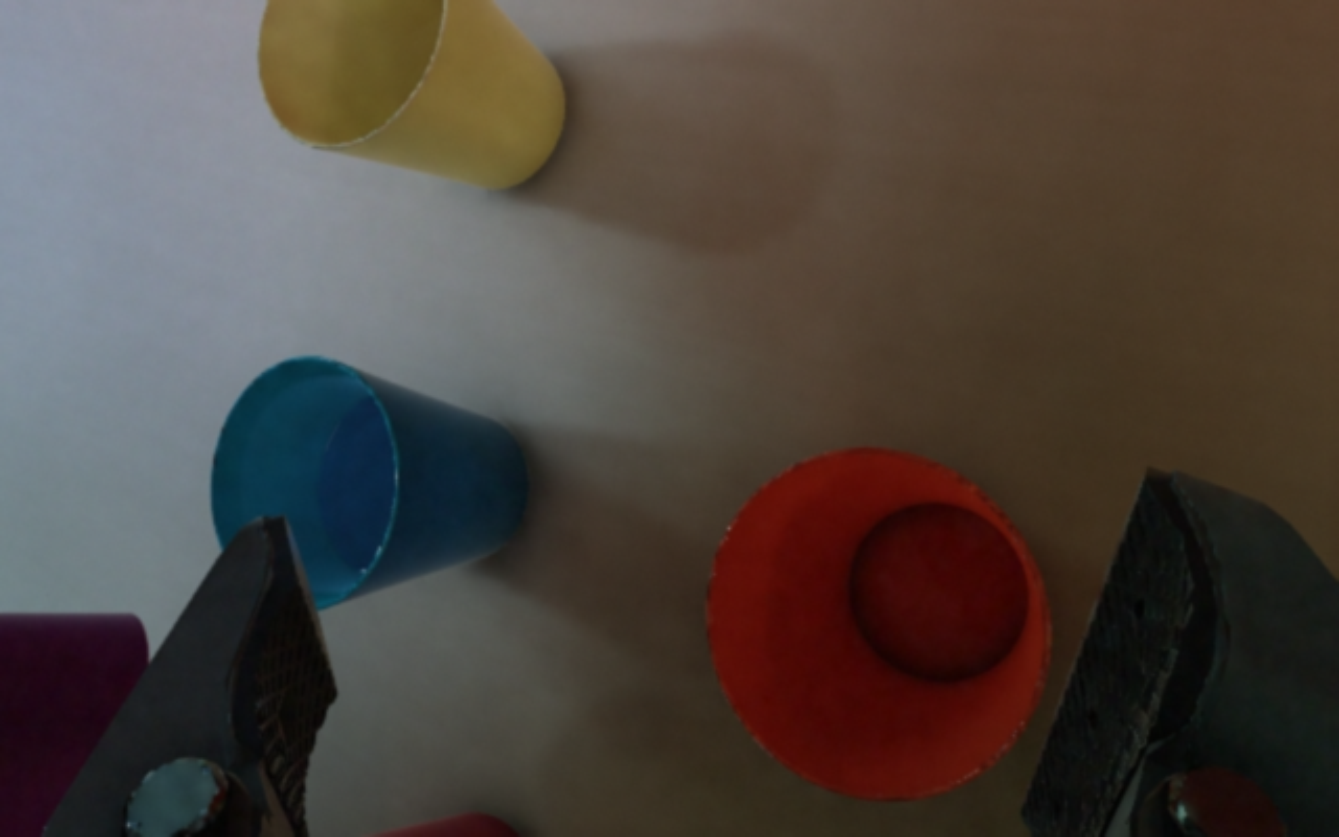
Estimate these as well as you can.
measured depth of the blue plastic cup at (356,522) ... 33 centimetres.
gripper opening for the orange-red plastic cup at (848,599) ... 8 centimetres.
camera range to the orange-red plastic cup at (848,599) ... 29 centimetres.
